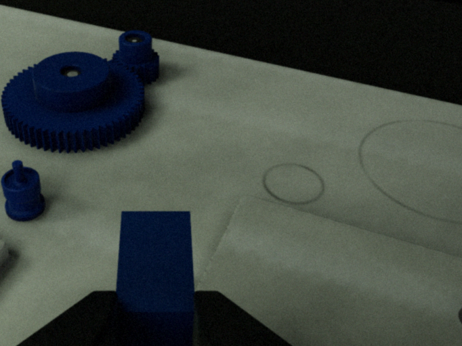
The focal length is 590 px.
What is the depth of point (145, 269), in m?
0.09
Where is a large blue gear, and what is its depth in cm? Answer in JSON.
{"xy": [110, 98], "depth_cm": 25.4}
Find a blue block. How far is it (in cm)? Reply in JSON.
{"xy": [168, 322], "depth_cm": 9.0}
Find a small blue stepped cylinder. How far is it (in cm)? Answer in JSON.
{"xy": [28, 189], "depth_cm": 20.3}
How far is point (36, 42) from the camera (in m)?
0.31
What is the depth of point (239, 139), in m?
0.25
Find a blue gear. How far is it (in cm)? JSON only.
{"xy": [139, 58], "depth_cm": 27.4}
